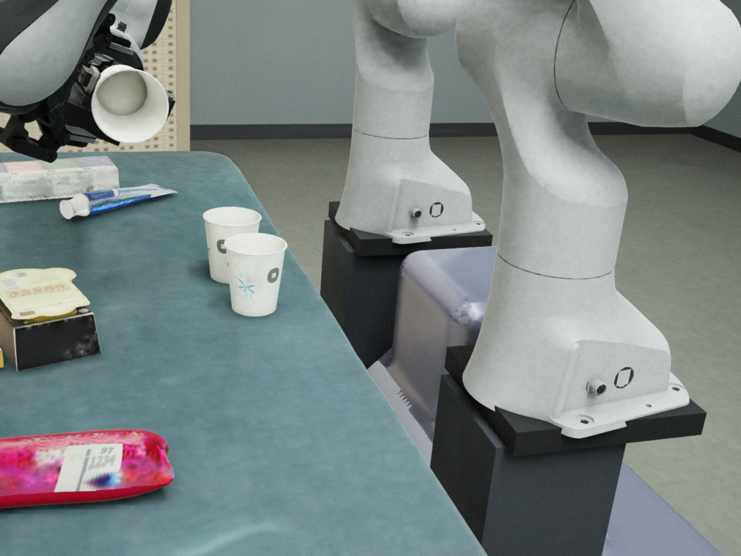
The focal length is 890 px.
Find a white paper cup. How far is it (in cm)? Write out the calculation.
Location: (115, 108)
Endpoints: (93, 93), (166, 118)
Span in the image = √((166 - 93)² + (118 - 93)²) = 77 px
True span ≈ 7.2 cm
Depth = focal length · true span / span in the image = 890 · 7.2 / 77 = 83.2 cm
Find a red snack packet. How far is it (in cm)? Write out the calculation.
Location: (29, 465)
Endpoints: (82, 431), (87, 502)
Span in the image = √((87 - 82)² + (502 - 431)²) = 71 px
True span ≈ 5.8 cm
Depth = focal length · true span / span in the image = 890 · 5.8 / 71 = 72.7 cm
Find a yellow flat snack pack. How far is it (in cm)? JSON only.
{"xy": [60, 300], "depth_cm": 88.6}
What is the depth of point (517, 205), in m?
0.79
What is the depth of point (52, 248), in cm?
117.5
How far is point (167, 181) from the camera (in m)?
1.49
